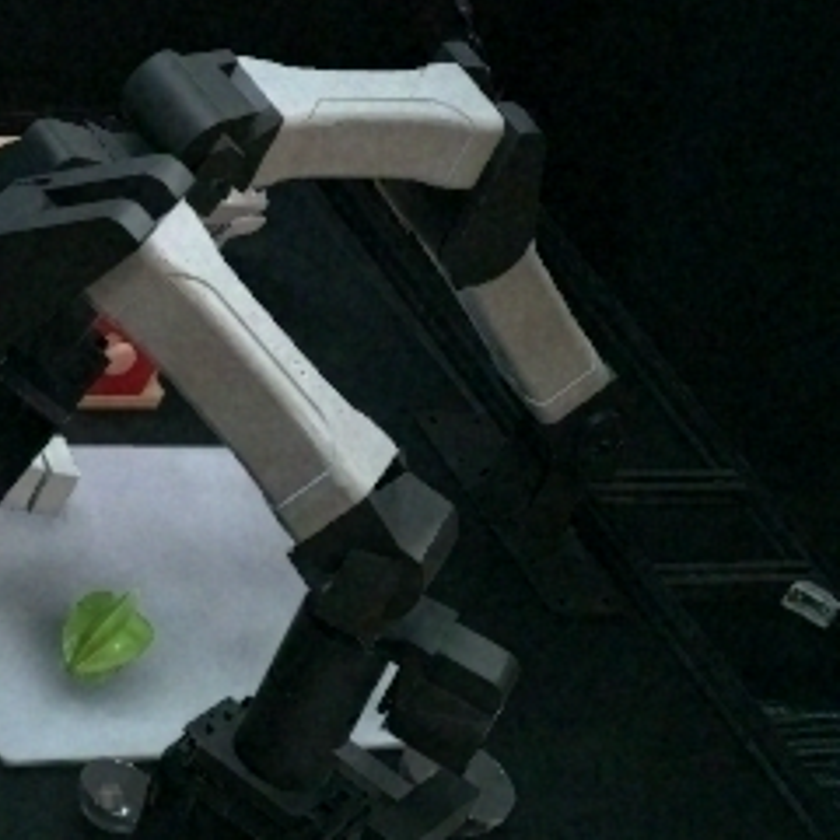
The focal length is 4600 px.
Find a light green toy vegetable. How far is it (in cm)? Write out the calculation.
Position in the image: (117, 631)
Edges: (78, 602), (125, 663)
Size in the image = √((125 - 78)² + (663 - 602)²) = 77 px
True size ≈ 4.9 cm
Distance = focal length · true size / size in the image = 4600 · 4.9 / 77 = 292.7 cm
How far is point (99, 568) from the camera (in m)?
2.867
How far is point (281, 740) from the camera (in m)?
2.502
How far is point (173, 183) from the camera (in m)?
2.449
